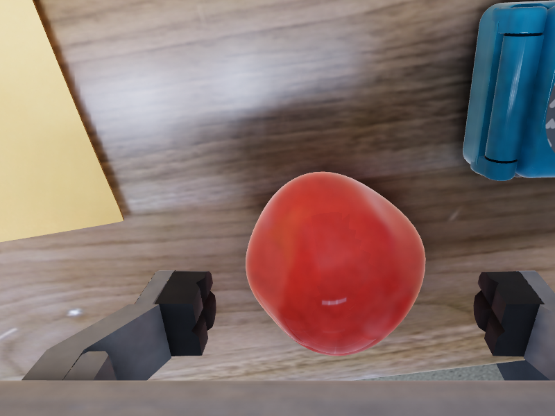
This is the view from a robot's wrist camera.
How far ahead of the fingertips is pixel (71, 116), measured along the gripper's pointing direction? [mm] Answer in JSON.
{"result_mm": 39}

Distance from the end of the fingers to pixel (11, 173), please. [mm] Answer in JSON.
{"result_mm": 129}

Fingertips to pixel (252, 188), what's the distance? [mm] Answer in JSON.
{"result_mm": 57}

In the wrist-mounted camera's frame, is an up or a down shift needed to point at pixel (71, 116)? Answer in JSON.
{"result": "up"}

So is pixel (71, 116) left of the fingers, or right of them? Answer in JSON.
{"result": "left"}

